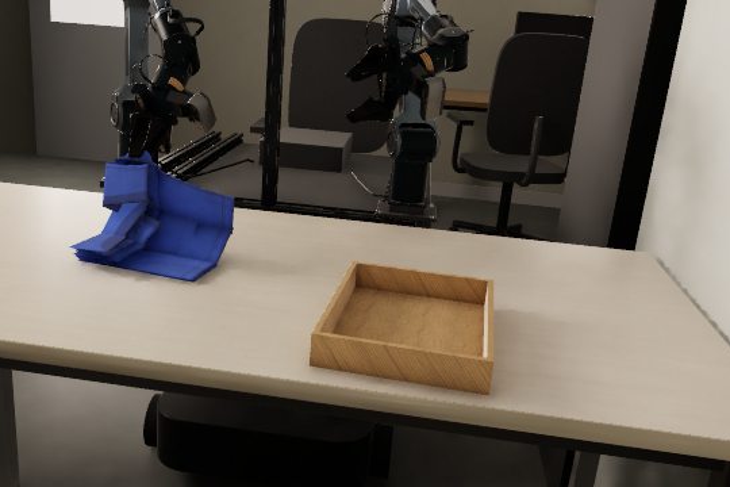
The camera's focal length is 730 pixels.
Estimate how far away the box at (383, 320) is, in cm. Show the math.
Real size ≈ 21.3 cm
Endpoints: (323, 311), (493, 338)
Size in pixels = √((493 - 323)² + (338 - 311)²) = 172 px
Depth = focal length · real size / size in pixels = 730 · 21.3 / 172 = 90.4 cm
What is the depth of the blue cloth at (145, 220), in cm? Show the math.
Real size ≈ 21.3 cm
Endpoints: (102, 201), (221, 254)
Size in pixels = √((221 - 102)² + (254 - 201)²) = 130 px
Depth = focal length · real size / size in pixels = 730 · 21.3 / 130 = 119.6 cm
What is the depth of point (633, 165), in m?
1.526
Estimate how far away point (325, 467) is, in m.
1.741
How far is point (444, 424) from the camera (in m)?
0.878
